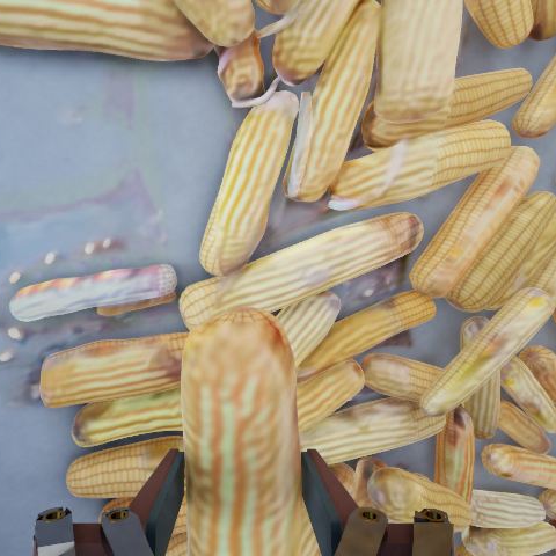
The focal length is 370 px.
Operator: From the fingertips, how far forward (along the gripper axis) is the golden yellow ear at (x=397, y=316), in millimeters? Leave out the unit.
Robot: 196
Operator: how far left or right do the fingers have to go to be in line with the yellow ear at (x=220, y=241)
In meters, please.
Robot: left 0.02
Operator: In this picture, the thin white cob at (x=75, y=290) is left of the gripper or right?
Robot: left
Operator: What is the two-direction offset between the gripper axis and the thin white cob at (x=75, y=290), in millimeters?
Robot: left 127, then up 91
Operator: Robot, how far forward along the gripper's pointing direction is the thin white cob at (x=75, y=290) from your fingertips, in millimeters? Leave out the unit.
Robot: 100
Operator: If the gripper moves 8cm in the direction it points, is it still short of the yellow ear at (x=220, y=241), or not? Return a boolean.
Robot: true
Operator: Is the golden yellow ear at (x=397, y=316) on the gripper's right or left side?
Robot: right
